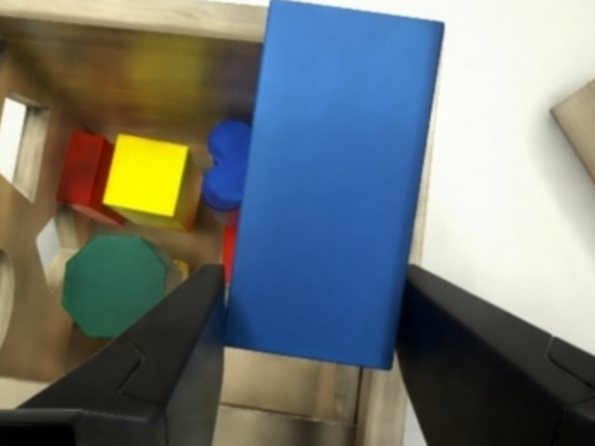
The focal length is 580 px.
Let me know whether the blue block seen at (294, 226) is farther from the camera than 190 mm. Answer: no
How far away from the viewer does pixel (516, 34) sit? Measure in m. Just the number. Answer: 0.317
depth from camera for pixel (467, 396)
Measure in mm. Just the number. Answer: 82
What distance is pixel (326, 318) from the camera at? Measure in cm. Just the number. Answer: 10.0
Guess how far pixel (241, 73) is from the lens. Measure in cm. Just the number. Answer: 18.0
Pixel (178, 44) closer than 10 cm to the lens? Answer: no
